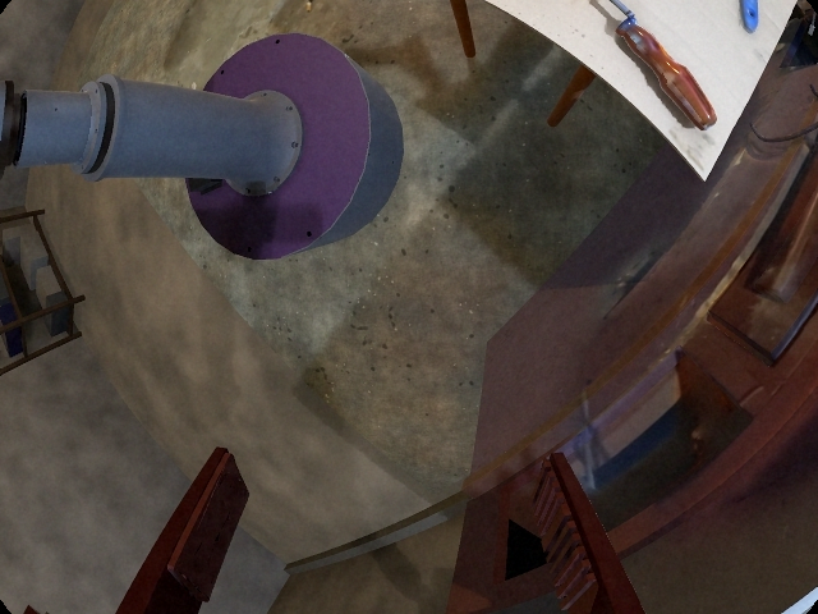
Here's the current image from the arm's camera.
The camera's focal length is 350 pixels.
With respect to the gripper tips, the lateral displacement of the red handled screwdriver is 22.6 cm to the right.
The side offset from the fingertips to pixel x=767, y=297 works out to 35.1 cm to the right.
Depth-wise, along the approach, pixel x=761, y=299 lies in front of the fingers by 13.2 cm.
